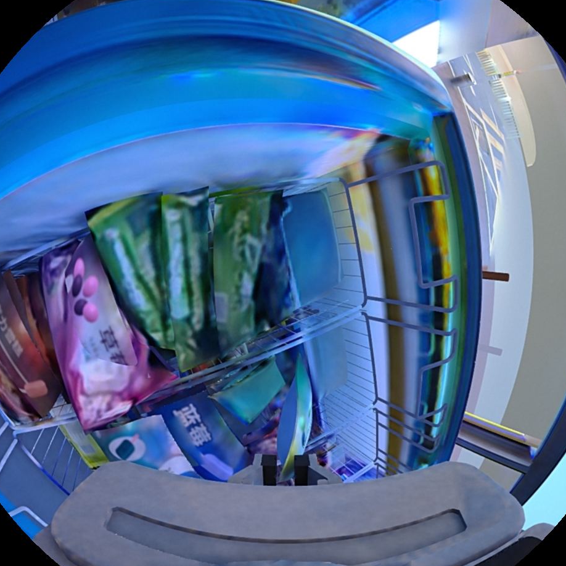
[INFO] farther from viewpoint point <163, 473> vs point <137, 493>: point <163, 473>
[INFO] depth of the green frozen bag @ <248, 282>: 10.0 in
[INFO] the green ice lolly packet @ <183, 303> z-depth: 8.9 in
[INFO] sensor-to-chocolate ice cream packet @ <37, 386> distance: 6.3 in
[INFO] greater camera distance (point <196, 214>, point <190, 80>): point <196, 214>
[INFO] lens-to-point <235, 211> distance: 9.5 in
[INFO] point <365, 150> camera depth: 9.3 in
